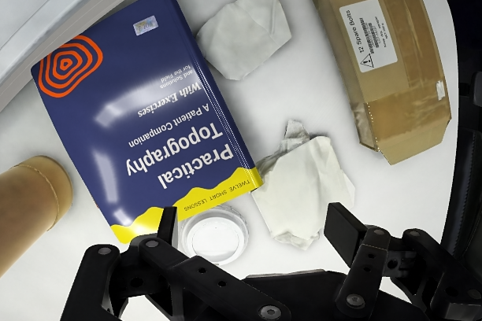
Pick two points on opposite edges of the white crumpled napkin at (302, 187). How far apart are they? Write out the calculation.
Real size ≈ 13.7 cm
Endpoints: (269, 231), (333, 147)
Apparent size = √((333 - 269)² + (231 - 147)²) = 106 px
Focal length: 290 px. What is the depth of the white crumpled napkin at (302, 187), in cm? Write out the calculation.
Distance from the camera = focal length · real size / apparent size = 290 · 13.7 / 106 = 37.5 cm
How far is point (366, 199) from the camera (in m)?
0.373
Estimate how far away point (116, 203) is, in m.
0.320
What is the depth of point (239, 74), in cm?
33.0
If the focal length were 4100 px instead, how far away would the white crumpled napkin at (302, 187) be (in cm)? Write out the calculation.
Distance from the camera = focal length · real size / apparent size = 4100 · 13.7 / 106 = 529.9 cm
